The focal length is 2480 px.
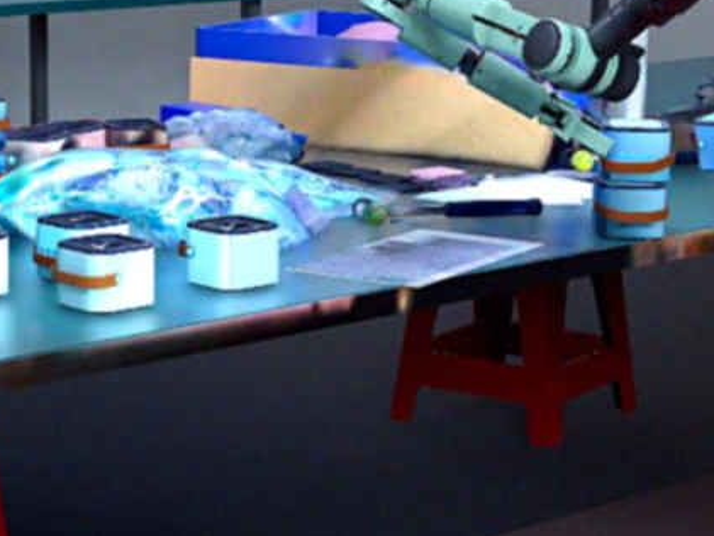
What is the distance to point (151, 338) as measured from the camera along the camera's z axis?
2.541m

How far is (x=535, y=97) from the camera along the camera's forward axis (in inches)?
120.17

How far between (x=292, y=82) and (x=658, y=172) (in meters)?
0.875

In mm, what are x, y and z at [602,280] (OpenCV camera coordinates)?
(509, 26, 5132)

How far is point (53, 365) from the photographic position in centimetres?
245.6

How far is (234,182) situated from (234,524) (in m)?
1.496

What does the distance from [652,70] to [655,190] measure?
6.043 feet

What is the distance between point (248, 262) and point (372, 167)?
0.909 m

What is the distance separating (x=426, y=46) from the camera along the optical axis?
10.073ft

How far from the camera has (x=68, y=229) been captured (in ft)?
8.996

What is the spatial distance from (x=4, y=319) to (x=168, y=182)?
0.452 meters

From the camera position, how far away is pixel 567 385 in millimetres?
5003

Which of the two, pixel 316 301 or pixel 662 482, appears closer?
pixel 316 301

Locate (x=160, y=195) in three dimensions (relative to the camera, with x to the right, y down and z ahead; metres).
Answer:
(-0.236, -0.087, 2.978)

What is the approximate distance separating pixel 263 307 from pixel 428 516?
1.878 meters

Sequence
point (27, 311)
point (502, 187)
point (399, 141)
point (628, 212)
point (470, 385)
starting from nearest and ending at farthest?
point (27, 311)
point (628, 212)
point (502, 187)
point (399, 141)
point (470, 385)

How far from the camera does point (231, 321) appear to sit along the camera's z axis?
261.6cm

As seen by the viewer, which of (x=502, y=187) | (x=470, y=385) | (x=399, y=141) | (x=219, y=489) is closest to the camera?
(x=502, y=187)

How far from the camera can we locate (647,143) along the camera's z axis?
10.051ft

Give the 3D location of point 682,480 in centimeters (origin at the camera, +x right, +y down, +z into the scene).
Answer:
(62.2, 40.6, 473.6)

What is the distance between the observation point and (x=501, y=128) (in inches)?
142.93

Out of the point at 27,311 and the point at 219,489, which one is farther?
the point at 219,489
